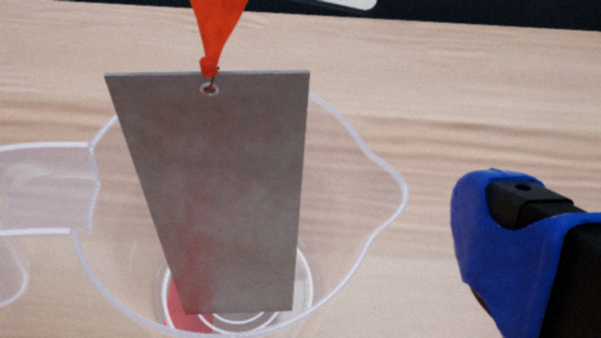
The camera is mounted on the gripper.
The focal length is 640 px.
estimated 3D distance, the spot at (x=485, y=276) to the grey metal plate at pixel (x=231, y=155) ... 7.2 cm
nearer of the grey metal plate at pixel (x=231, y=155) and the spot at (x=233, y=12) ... the spot at (x=233, y=12)
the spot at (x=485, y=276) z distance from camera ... 11.4 cm
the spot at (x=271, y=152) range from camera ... 16.0 cm
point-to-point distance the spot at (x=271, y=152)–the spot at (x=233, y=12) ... 4.4 cm
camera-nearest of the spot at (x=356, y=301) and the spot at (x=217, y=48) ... the spot at (x=217, y=48)
